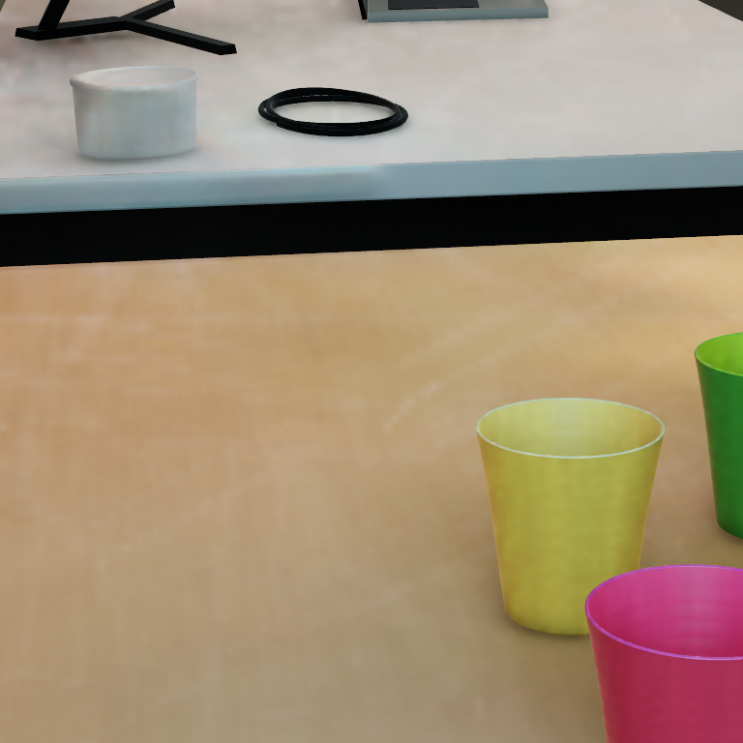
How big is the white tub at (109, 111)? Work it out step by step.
Actual span ≈ 10.8 cm
Edge pixels: (74, 112), (197, 112)
Span in pixels = 197 - 74 = 123 px
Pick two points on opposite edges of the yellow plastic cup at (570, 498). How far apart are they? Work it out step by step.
Actual span ≈ 10.4 cm
Edge pixels: (570, 397), (570, 634)
Span in pixels = 634 - 397 = 237 px
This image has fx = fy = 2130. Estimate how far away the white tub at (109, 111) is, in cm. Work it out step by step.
Distance from the camera = focal length · actual span / span in pixels = 2130 · 10.8 / 123 = 187.0 cm
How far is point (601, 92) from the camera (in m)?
2.110
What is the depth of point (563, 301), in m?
1.368
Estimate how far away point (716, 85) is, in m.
2.124
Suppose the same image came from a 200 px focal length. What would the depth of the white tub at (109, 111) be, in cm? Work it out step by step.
Distance from the camera = focal length · actual span / span in pixels = 200 · 10.8 / 123 = 17.6 cm
